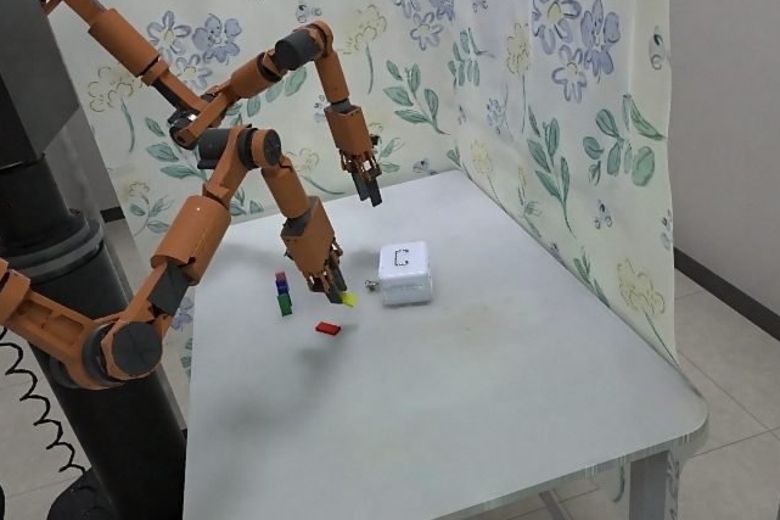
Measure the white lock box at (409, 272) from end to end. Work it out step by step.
Physical size: about 9.9 cm
Endpoints: (378, 276), (431, 270)
Apparent size = sqrt((431 - 378)^2 + (276 - 270)^2) = 53 px
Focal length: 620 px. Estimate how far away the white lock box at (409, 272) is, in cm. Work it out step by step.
Depth = focal length * physical size / apparent size = 620 * 9.9 / 53 = 115.8 cm
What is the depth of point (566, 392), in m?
0.857
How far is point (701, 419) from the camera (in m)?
0.779
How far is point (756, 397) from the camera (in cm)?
174.0
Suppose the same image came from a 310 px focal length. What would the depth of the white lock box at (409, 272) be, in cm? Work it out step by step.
Depth = focal length * physical size / apparent size = 310 * 9.9 / 53 = 57.9 cm
